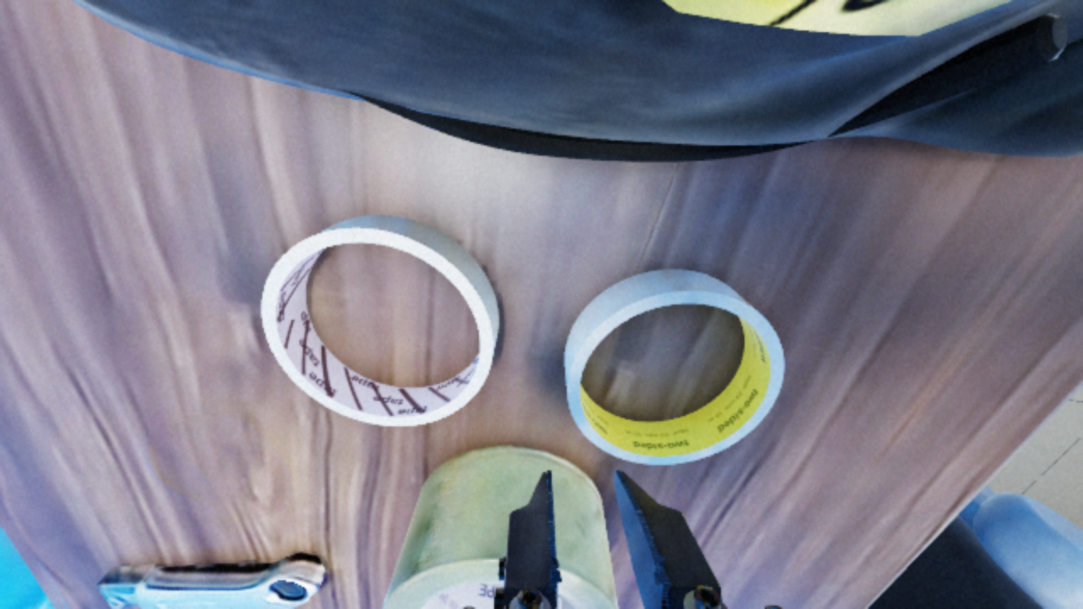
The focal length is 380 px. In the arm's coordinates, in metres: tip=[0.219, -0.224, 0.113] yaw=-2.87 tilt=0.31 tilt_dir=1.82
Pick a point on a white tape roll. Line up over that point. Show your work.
White tape roll: pixel (736, 422)
Where the gripper would land: (577, 419)
Error right in the picture: about 0.077 m
Error up in the picture: about -0.005 m
Picture right, in the arm's axes = (cos(yaw), sin(yaw)) = (cos(-2.87), sin(-2.87)) = (-0.963, -0.268)
Picture up, in the arm's axes = (-sin(yaw), cos(yaw)) = (0.268, -0.963)
Move = error right * picture right + error up * picture up = 0.077 * (-0.963, -0.268) + (-0.005) * (0.268, -0.963) = (-0.075, -0.016) m
New position = tip + move = (0.219, -0.224) + (-0.075, -0.016) = (0.144, -0.240) m
Length of the move = sqrt((-0.075)^2 + (-0.016)^2) = 0.077 m
Lined up before the move (within 0.02 m)? 0.077 >= 0.02, so no
